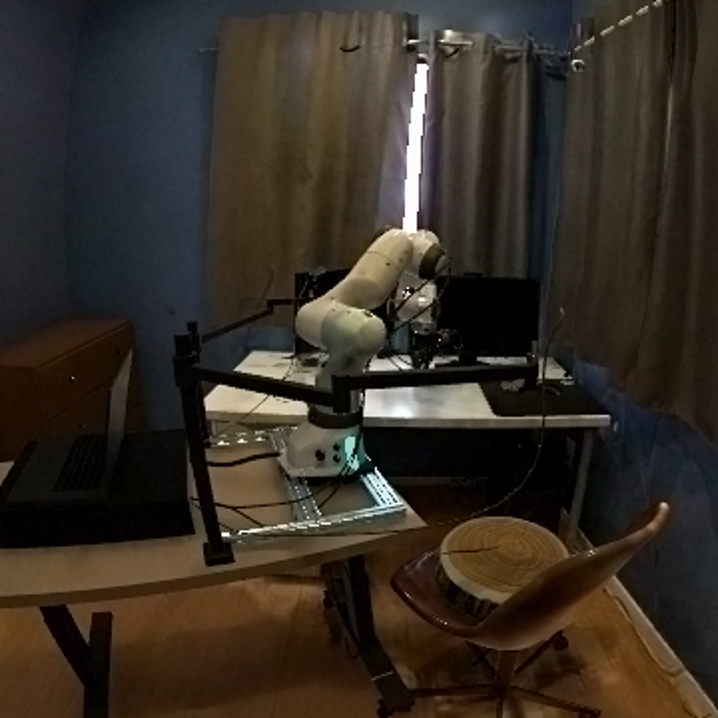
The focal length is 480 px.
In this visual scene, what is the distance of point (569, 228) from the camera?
1831 millimetres

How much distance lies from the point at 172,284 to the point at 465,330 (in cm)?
147.3

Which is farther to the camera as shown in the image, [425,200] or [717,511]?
[425,200]

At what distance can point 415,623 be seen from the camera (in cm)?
158.0

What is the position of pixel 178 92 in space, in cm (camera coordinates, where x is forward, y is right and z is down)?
(204.9, -95.6, -129.3)

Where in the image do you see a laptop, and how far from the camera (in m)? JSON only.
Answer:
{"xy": [50, 485], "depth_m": 0.889}

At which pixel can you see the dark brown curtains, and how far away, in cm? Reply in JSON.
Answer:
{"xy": [711, 302], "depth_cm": 99.2}

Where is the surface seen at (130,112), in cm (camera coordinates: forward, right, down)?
(209.0, -123.6, -123.2)

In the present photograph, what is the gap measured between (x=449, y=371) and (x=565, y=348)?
167.0 cm

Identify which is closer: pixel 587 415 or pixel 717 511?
pixel 717 511

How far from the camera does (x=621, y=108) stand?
1.423 metres

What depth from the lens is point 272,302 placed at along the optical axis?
66.81 inches

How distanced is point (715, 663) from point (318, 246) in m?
2.247

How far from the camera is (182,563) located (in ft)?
2.839

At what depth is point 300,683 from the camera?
1329 millimetres

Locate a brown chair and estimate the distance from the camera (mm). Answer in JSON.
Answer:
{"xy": [571, 599], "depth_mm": 814}

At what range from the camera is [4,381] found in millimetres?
1623

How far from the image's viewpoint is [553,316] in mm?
2001

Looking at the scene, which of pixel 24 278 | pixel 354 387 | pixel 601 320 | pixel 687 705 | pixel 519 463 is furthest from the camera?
pixel 24 278

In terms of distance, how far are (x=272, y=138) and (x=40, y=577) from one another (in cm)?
191.4

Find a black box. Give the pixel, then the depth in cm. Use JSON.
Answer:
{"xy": [144, 475], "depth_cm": 100.1}
